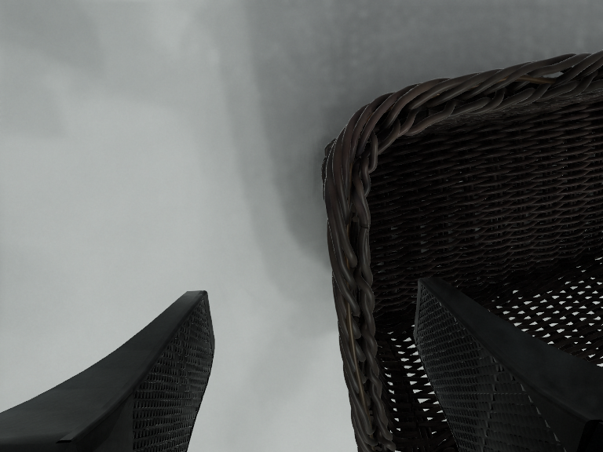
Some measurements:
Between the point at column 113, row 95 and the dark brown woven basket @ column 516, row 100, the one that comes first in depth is the dark brown woven basket @ column 516, row 100.
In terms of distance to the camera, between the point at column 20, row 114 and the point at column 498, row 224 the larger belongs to the point at column 498, row 224.
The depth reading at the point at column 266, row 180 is 249 millimetres.
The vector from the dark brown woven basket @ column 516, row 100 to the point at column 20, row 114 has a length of 226 millimetres.
